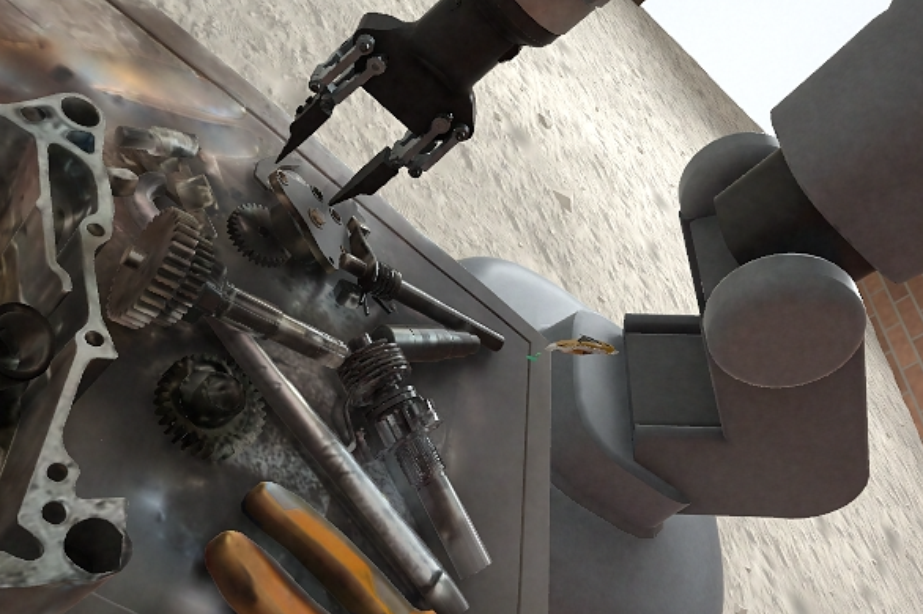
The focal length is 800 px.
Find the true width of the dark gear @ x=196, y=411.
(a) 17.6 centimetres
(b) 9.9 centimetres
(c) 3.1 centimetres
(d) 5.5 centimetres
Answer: (d) 5.5 centimetres
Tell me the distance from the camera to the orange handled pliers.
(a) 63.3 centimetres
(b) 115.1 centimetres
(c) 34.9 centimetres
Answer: (c) 34.9 centimetres
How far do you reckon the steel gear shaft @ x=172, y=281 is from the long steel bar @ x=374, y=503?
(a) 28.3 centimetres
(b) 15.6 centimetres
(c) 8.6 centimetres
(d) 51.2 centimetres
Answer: (b) 15.6 centimetres
